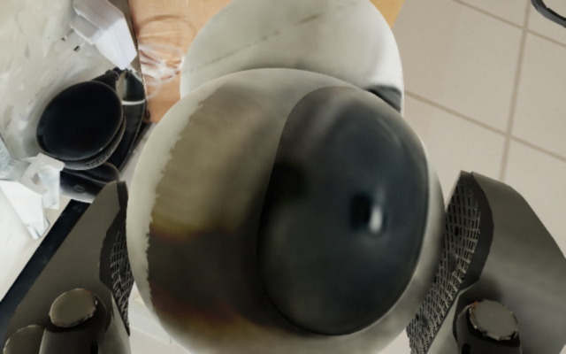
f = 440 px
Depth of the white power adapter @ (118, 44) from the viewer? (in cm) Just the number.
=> 49.8
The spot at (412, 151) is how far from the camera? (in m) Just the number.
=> 0.090
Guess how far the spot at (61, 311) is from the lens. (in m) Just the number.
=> 0.078
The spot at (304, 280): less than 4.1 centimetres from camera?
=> nope
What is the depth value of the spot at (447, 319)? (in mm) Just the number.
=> 90
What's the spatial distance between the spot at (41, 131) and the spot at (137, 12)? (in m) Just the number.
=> 0.177
